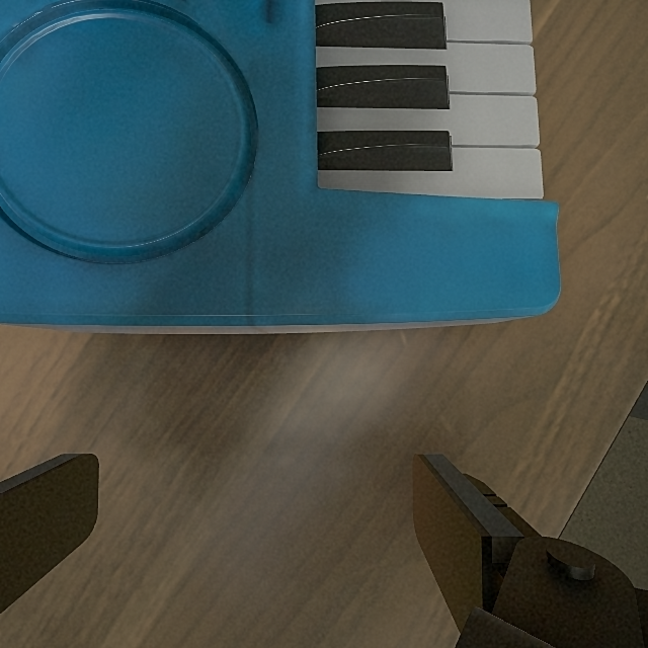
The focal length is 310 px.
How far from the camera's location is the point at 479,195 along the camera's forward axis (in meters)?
0.090

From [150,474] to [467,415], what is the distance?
12.0cm

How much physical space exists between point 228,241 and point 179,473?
0.091m

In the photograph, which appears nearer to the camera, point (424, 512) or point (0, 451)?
point (424, 512)

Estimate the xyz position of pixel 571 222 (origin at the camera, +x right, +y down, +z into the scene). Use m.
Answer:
(0.098, -0.040, 0.124)

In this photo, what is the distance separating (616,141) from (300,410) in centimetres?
16.6

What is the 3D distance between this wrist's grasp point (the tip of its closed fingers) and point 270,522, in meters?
0.037

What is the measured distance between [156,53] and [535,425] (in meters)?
0.165

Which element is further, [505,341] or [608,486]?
[608,486]

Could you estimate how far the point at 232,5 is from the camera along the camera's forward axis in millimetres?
80

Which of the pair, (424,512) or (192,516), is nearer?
(424,512)

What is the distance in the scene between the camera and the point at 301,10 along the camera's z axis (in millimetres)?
82

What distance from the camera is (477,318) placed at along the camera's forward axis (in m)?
0.085

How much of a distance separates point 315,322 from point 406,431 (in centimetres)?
6.6

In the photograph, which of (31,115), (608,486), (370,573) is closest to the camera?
(31,115)

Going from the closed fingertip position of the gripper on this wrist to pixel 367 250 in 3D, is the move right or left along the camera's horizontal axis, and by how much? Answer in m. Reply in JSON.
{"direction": "right", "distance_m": 0.030}

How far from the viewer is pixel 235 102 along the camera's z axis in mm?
78

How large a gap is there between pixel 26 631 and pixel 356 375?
0.489ft

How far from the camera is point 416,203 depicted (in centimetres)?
8.3

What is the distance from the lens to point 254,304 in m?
0.075

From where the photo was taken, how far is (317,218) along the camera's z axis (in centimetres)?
7.8

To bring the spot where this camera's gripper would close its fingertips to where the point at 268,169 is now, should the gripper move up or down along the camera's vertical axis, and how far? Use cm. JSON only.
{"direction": "up", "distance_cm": 8.3}

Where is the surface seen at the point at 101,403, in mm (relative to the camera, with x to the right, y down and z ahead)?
(-84, 30, 118)

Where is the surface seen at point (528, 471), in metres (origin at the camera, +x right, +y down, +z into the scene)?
(0.076, 0.055, 0.117)

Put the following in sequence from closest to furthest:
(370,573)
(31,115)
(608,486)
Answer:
(31,115) < (370,573) < (608,486)

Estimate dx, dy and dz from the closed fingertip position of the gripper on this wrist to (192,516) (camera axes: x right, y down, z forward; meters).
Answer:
(-0.030, 0.026, 0.024)

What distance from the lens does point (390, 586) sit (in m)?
0.114
